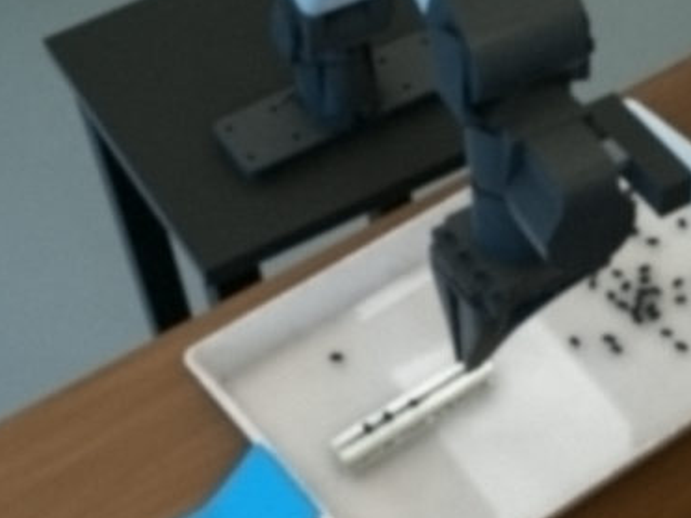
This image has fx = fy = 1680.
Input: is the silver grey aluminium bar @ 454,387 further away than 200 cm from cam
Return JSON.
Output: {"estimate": false}
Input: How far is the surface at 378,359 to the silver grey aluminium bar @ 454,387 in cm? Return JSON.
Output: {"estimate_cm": 7.3}
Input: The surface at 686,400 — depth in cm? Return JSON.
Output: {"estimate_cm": 110.9}
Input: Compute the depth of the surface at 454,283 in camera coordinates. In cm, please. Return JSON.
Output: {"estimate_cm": 103.7}
